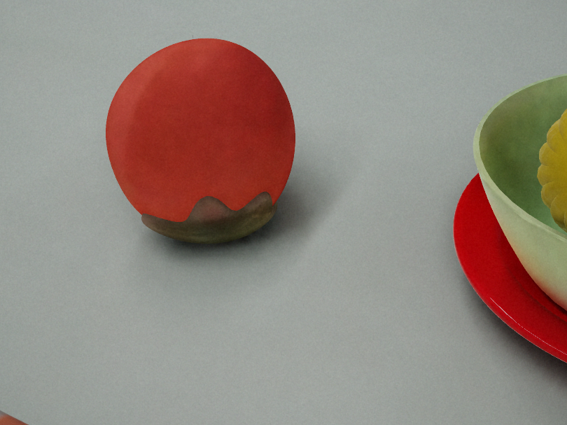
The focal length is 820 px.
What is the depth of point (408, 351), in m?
0.191
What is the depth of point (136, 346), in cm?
20.0
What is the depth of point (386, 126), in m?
0.276
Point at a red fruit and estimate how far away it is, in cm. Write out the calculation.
Position in the image: (228, 138)
Opposite edges: (200, 38), (200, 243)
Apparent span = 243 - 38 = 205 px
Physical span ~ 5.5 cm
Depth = focal length * physical span / apparent span = 820 * 5.5 / 205 = 22.0 cm
